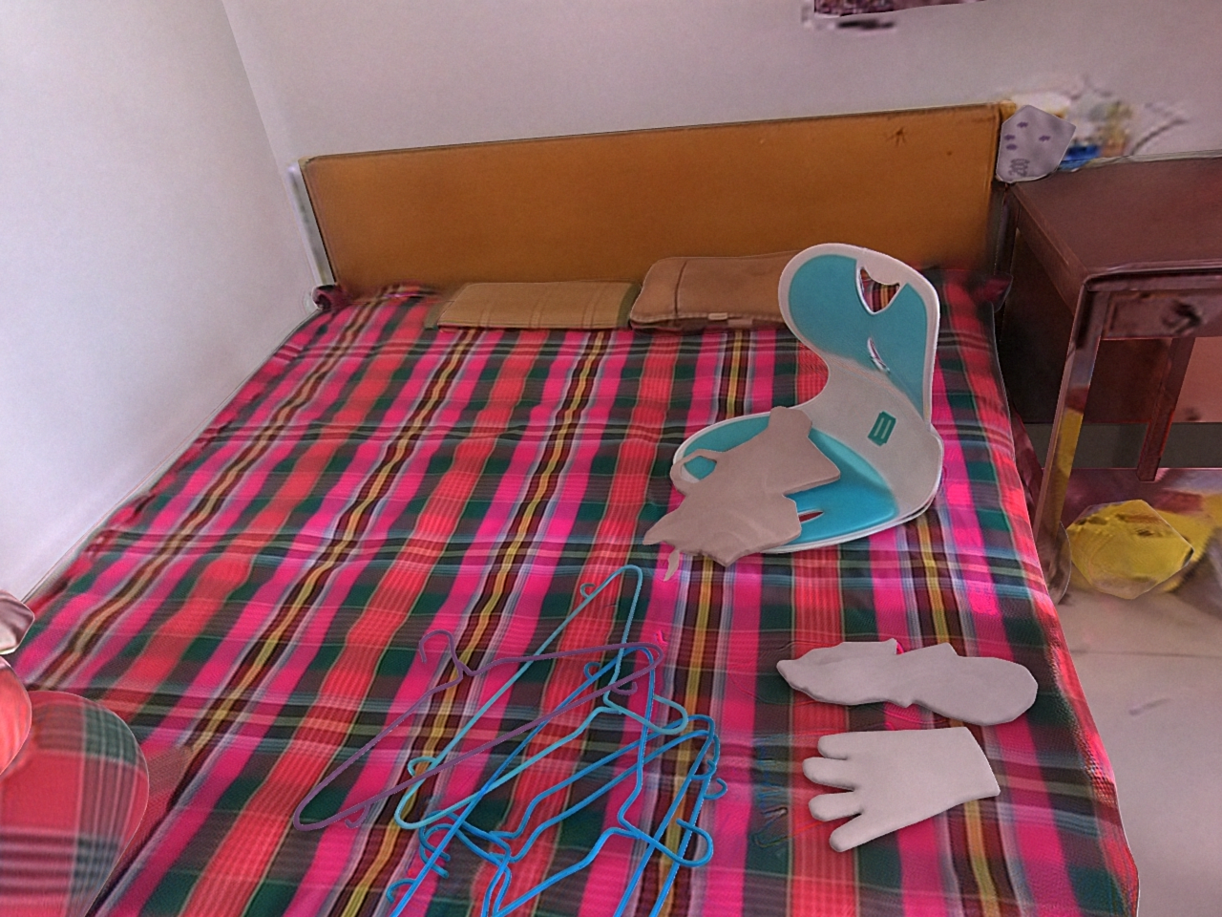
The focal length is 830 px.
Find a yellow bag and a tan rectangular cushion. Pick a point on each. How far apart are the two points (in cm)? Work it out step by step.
Yellow bag: pixel (1151, 552), depth ≈ 161.7 cm
Tan rectangular cushion: pixel (609, 308), depth ≈ 177.8 cm
Gap in the image plane ≈ 116.5 cm
Depth gap = 177.8 - 161.7 = 16.1 cm
Total distance = √(gap in the image plane² + depth gap²) = √(116.5² + 16.1²) = 117.6 cm
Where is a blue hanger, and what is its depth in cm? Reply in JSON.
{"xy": [596, 848], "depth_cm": 78.3}
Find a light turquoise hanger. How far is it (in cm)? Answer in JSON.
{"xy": [614, 709], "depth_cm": 92.2}
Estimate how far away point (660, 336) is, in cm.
170.6
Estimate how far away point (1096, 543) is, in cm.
165.8
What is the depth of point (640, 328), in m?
1.697
